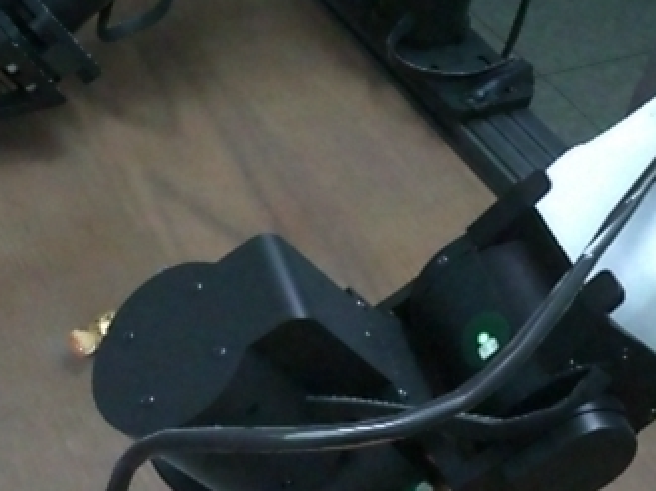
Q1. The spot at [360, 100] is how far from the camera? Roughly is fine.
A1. About 37 in.

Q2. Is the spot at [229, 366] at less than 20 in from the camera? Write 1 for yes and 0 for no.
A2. 1

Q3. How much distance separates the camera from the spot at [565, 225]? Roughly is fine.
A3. About 16 in.

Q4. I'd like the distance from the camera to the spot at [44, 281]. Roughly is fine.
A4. About 29 in.

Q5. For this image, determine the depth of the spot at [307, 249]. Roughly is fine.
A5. About 32 in.

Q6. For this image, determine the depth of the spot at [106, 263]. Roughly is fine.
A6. About 30 in.

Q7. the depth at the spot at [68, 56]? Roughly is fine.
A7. About 30 in.

